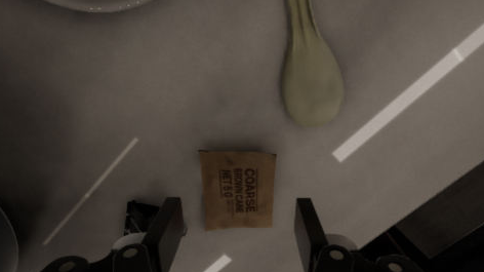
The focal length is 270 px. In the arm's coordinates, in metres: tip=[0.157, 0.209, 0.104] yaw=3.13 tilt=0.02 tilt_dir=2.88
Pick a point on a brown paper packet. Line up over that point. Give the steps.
Brown paper packet: at (237, 196)
Going straight down, the gripper lands at: (239, 183)
Gap right in the picture ~ -0.002 m
Gap up in the picture ~ -0.010 m
Picture right, in the arm's axes = (cos(yaw), sin(yaw)) = (cos(3.13), sin(3.13)) = (-1.000, 0.012)
Picture up, in the arm's axes = (-sin(yaw), cos(yaw)) = (-0.012, -1.000)
Move = gap right * picture right + gap up * picture up = -0.002 * (-1.000, 0.012) + (-0.010) * (-0.012, -1.000) = (0.002, 0.010) m
Target = tip + move = (0.157, 0.209) + (0.002, 0.010) = (0.159, 0.219) m
Length of the move = sqrt(0.002**2 + 0.010**2) = 0.010 m
Lined up before the move (within 0.02 m)? 0.010 < 0.02, so yes
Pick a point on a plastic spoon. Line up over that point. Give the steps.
Plastic spoon: at (323, 96)
Going straight down, the gripper lands at: (239, 183)
Gap right in the picture ~ 0.047 m
Gap up in the picture ~ 0.056 m
Picture right, in the arm's axes = (cos(yaw), sin(yaw)) = (cos(3.13), sin(3.13)) = (-1.000, 0.012)
Picture up, in the arm's axes = (-sin(yaw), cos(yaw)) = (-0.012, -1.000)
Move = gap right * picture right + gap up * picture up = 0.047 * (-1.000, 0.012) + 0.056 * (-0.012, -1.000) = (-0.048, -0.055) m
Target = tip + move = (0.157, 0.209) + (-0.048, -0.055) = (0.109, 0.154) m
Length of the move = sqrt((-0.048)**2 + (-0.055)**2) = 0.073 m
Lined up before the move (within 0.02 m)? 0.073 >= 0.02, so no
